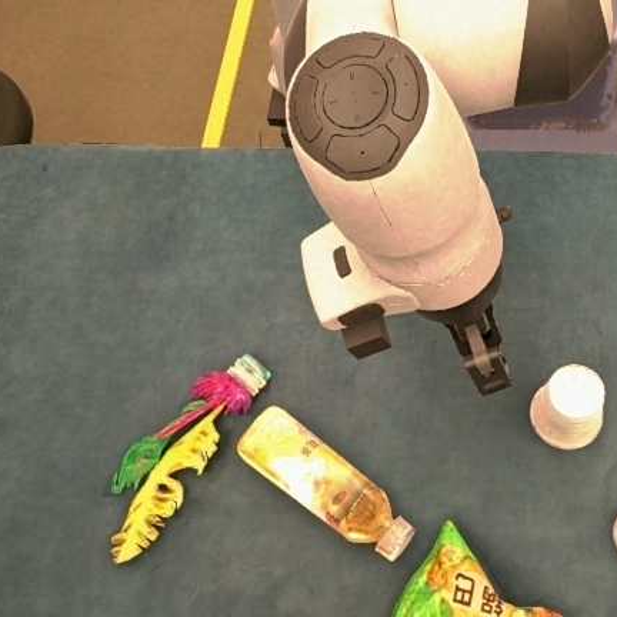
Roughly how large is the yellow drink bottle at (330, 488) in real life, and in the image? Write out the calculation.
Real size ≈ 16.6 cm
Endpoints: (251, 425), (384, 531)
Size in the image = sqrt((384 - 251)^2 + (531 - 425)^2) = 170 px
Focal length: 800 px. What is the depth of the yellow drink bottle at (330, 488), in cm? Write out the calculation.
Distance = focal length * real size / size in the image = 800 * 16.6 / 170 = 78.1 cm
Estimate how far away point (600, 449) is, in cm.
81.8
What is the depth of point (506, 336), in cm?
87.1
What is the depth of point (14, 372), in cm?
88.2
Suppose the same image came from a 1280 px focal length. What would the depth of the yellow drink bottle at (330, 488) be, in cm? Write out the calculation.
Distance = focal length * real size / size in the image = 1280 * 16.6 / 170 = 125.0 cm
